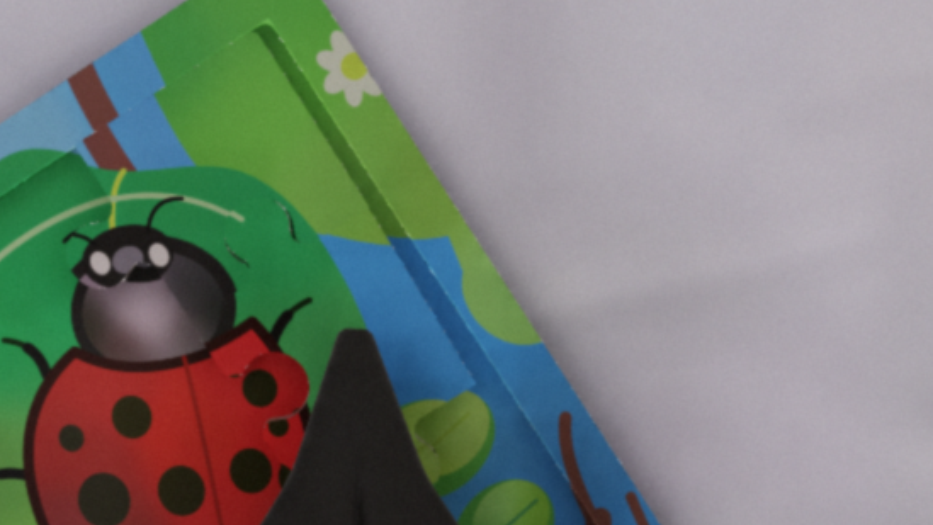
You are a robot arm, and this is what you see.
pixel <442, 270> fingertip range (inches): 1.5
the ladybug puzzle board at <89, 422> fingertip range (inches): 2.6
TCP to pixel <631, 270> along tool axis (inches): 1.4
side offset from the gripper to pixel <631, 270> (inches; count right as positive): 2.2
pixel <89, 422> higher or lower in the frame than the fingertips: lower
